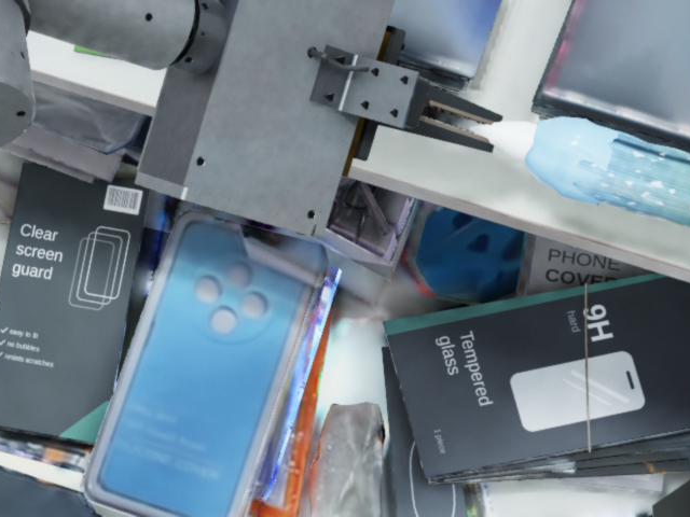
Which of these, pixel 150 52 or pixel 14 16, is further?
pixel 150 52

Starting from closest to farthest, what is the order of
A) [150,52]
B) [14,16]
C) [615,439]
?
[14,16] < [150,52] < [615,439]

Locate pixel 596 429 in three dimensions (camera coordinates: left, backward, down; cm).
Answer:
(-15.5, -151.7, 10.5)

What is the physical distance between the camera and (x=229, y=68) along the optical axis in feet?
3.659

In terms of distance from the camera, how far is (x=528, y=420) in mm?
1520

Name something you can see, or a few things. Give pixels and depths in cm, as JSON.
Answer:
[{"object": "blue phone case", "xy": [217, 277], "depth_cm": 155.8}]

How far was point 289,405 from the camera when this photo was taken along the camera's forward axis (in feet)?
5.082

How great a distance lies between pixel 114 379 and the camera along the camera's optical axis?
156.9cm

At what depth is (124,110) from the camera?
1546 mm

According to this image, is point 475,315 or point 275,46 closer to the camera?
point 275,46

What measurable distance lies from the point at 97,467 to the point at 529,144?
44.0cm

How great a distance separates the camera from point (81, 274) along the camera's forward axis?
5.215 ft

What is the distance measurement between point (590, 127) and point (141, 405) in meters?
0.442

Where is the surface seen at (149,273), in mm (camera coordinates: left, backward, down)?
(127, -1597, 9)

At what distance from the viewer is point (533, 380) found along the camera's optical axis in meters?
1.527

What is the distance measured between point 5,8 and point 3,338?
0.597 m

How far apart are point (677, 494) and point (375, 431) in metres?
0.191

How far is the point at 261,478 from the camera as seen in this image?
5.040ft
